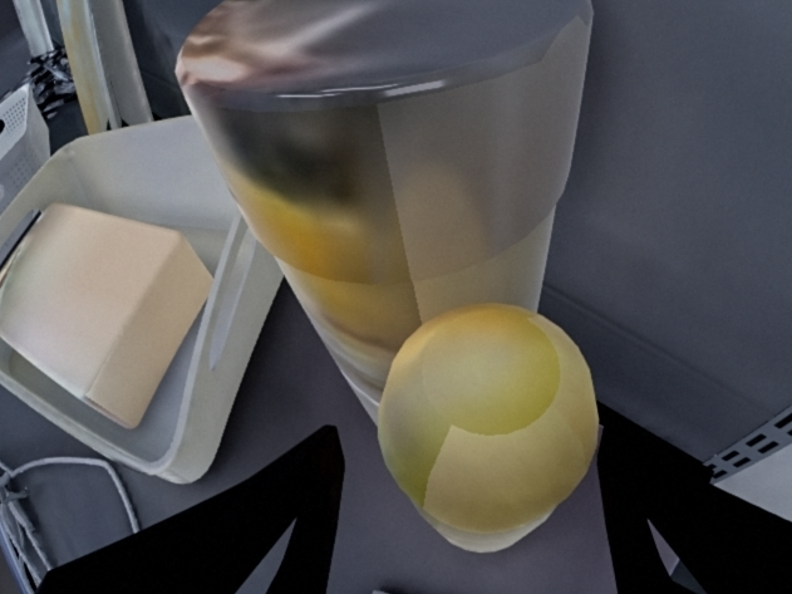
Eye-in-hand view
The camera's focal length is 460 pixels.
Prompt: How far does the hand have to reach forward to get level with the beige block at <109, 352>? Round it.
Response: Roughly 7 cm.

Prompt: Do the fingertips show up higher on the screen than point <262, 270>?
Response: No.

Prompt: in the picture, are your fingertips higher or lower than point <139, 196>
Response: Lower.

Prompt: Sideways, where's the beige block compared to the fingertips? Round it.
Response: Left 18 cm.

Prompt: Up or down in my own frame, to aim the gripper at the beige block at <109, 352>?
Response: Down.

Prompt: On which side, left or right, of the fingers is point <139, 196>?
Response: Left.

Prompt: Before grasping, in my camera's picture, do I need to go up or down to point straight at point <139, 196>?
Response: Up.

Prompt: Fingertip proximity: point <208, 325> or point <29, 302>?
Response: Point <208, 325>.

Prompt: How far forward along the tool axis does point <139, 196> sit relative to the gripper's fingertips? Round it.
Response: Roughly 21 cm.

